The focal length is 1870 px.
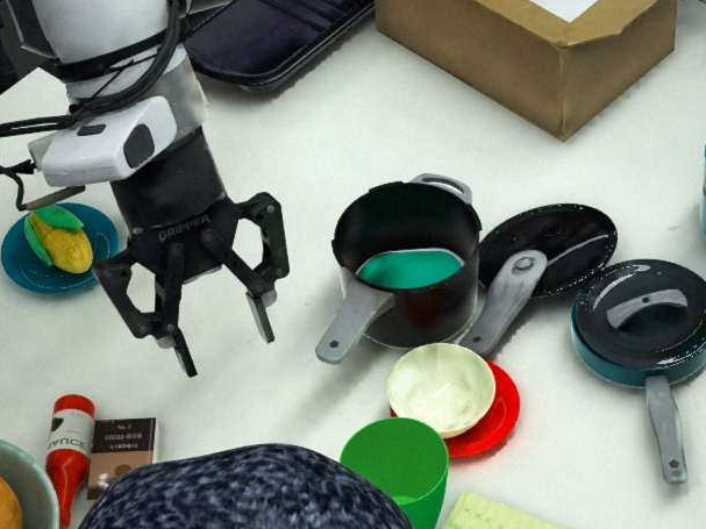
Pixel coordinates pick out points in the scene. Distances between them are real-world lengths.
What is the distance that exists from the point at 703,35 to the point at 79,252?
0.607m

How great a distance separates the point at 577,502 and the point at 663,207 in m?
0.311

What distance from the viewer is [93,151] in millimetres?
1221

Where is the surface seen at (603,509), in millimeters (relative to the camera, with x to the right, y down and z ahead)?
(183, 180, 1375)

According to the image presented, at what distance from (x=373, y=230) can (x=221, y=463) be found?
370 mm

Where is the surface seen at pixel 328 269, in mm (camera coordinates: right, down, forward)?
(-20, 4, 1557)

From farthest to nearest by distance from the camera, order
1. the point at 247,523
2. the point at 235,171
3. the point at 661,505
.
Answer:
the point at 235,171, the point at 661,505, the point at 247,523

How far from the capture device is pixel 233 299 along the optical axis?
1.542 m

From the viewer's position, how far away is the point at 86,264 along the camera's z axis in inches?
60.76

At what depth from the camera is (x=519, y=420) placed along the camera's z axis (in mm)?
1436

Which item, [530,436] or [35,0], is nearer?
[35,0]

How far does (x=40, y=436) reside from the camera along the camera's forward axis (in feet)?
4.792

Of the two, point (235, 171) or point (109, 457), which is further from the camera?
point (235, 171)

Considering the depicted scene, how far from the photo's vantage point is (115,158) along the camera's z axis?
3.977 feet

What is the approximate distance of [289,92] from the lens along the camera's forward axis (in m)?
1.707

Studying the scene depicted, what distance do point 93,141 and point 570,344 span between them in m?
0.449

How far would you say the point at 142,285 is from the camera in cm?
156.0
